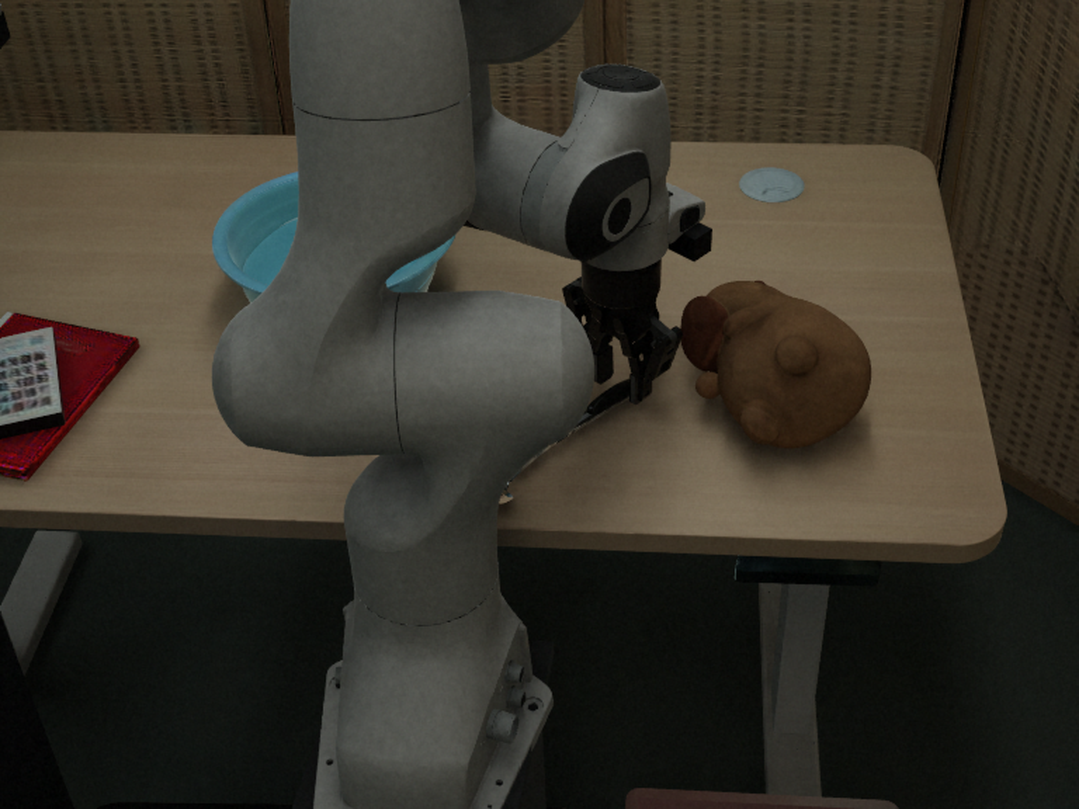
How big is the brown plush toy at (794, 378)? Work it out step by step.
True size ≈ 19.4 cm
Opposite edges: (700, 296), (847, 424)
Size in pixels = √((847 − 700)² + (424 − 296)²) = 195 px
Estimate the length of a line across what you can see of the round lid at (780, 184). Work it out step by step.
True size ≈ 7.8 cm
Opposite edges: (739, 184), (805, 184)
Size in pixels = 805 − 739 = 66 px
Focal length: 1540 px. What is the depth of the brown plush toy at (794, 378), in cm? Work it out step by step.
Depth = focal length × true size ÷ size in pixels = 1540 × 19.4 ÷ 195 = 153.2 cm
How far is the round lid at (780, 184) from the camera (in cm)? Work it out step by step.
Depth = focal length × true size ÷ size in pixels = 1540 × 7.8 ÷ 66 = 182.0 cm
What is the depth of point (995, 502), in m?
1.41
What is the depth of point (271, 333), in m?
0.99
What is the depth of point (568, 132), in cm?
128.5
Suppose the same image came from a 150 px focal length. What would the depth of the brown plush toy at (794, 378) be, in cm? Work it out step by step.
Depth = focal length × true size ÷ size in pixels = 150 × 19.4 ÷ 195 = 14.9 cm
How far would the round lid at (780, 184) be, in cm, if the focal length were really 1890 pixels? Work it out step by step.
Depth = focal length × true size ÷ size in pixels = 1890 × 7.8 ÷ 66 = 223.4 cm
